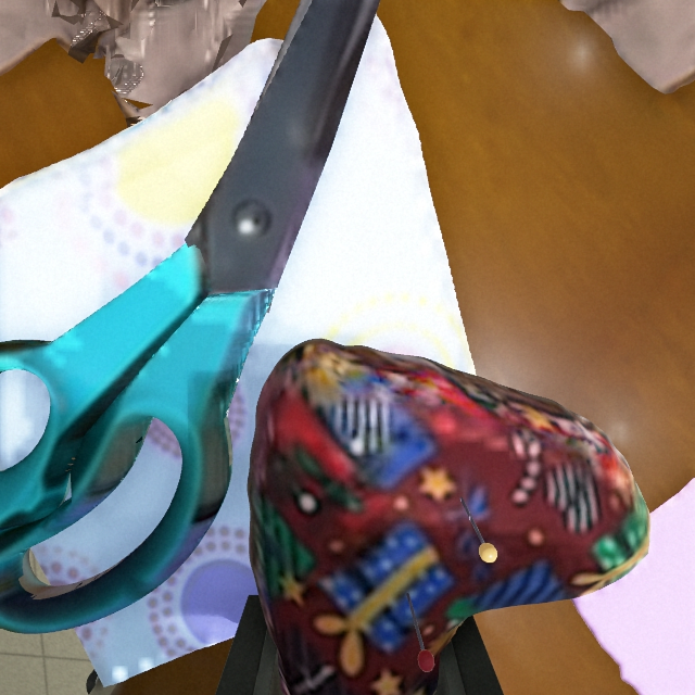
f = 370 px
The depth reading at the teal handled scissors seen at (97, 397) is 9.2 centimeters.
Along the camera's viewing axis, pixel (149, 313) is 9.2 centimeters out.
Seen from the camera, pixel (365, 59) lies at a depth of 9.2 centimeters.
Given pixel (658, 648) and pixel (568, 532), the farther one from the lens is pixel (658, 648).
